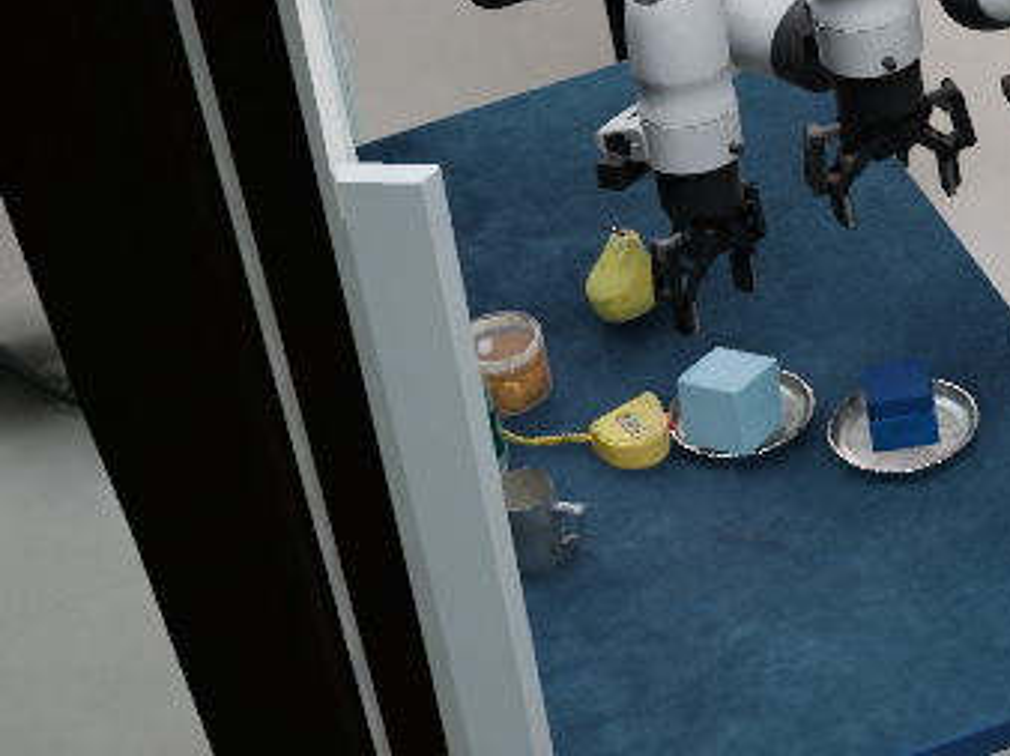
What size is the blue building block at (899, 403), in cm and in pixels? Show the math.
True span: about 8.0 cm
Endpoints: (894, 362), (906, 447)
Span in pixels = sqrt((906 - 894)^2 + (447 - 362)^2) = 86 px
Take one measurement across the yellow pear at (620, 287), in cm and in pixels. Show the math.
True span: about 9.0 cm
Endpoints: (620, 230), (620, 322)
Span in pixels = 322 - 230 = 92 px
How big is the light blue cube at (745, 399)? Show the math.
True span: about 9.4 cm
Endpoints: (681, 408), (782, 395)
Span in pixels = sqrt((782 - 681)^2 + (408 - 395)^2) = 102 px
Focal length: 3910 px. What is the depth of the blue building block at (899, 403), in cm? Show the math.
Depth = focal length * true span / span in pixels = 3910 * 8.0 / 86 = 363.7 cm
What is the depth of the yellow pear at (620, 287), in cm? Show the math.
Depth = focal length * true span / span in pixels = 3910 * 9.0 / 92 = 382.5 cm
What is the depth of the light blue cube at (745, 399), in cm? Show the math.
Depth = focal length * true span / span in pixels = 3910 * 9.4 / 102 = 360.3 cm
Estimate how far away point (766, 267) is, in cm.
383.6
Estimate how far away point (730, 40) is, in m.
3.440
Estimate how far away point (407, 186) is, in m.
2.136
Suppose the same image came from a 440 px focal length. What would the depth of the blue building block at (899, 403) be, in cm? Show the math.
Depth = focal length * true span / span in pixels = 440 * 8.0 / 86 = 40.9 cm
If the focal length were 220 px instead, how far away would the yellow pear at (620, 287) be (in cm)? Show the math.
Depth = focal length * true span / span in pixels = 220 * 9.0 / 92 = 21.5 cm
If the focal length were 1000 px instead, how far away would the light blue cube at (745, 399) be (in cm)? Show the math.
Depth = focal length * true span / span in pixels = 1000 * 9.4 / 102 = 92.2 cm
